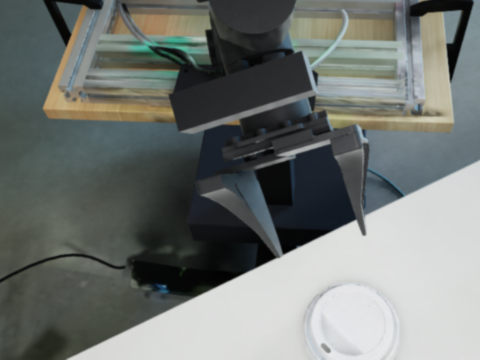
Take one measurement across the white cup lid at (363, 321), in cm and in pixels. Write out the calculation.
Physical size ~ 9.0 cm
Opposite edges: (302, 321), (399, 321)
Apparent size = 399 - 302 = 97 px
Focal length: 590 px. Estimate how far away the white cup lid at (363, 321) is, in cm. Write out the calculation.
Distance = focal length * physical size / apparent size = 590 * 9.0 / 97 = 54.7 cm
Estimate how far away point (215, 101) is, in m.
0.37
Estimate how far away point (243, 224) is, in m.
1.44
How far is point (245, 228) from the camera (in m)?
1.44
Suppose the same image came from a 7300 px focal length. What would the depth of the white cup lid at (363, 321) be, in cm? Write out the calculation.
Distance = focal length * physical size / apparent size = 7300 * 9.0 / 97 = 677.3 cm
